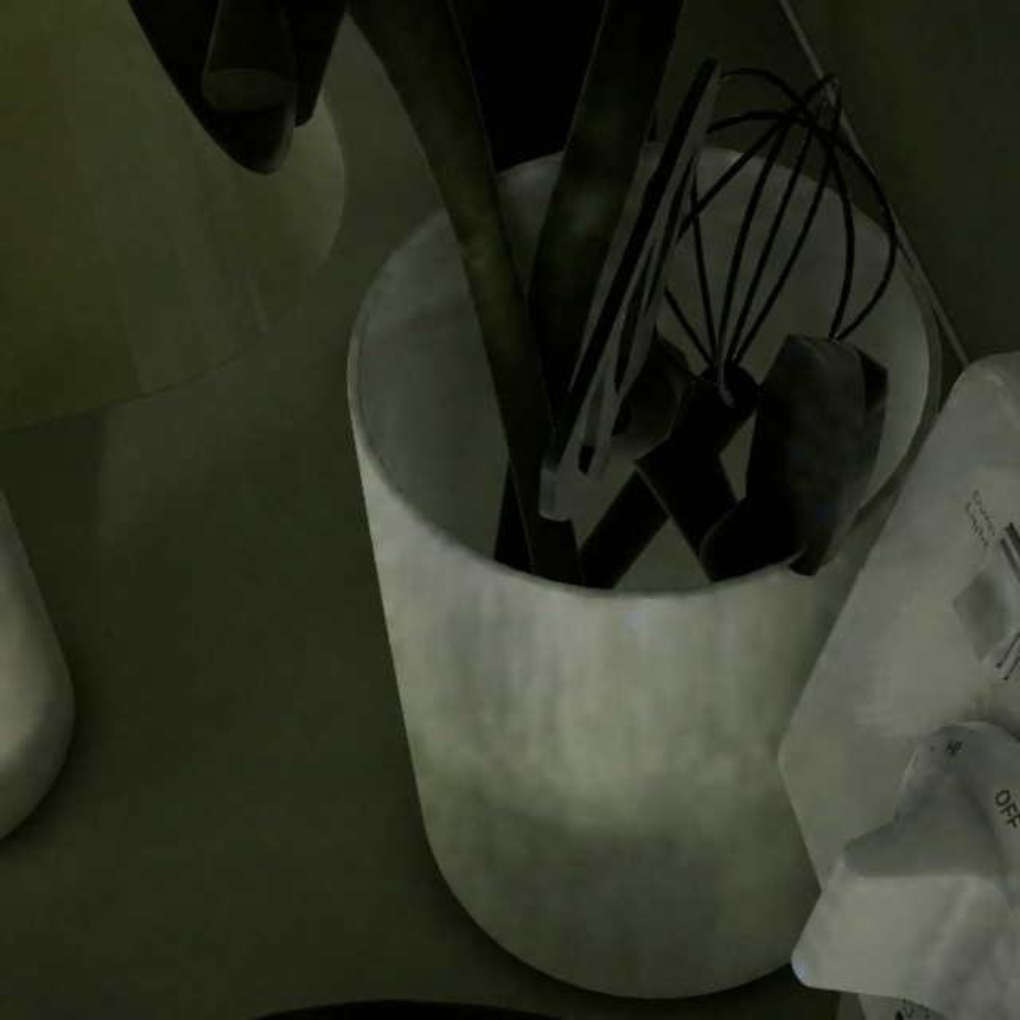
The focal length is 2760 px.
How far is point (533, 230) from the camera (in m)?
0.60
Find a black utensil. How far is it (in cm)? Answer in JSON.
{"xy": [243, 54], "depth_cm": 52.3}
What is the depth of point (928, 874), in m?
0.43
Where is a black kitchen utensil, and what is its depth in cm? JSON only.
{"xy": [826, 477], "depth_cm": 50.9}
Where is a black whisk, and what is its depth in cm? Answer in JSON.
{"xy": [724, 394], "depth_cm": 54.9}
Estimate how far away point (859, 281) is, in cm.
58.7
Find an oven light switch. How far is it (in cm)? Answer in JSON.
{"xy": [992, 600], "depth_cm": 44.6}
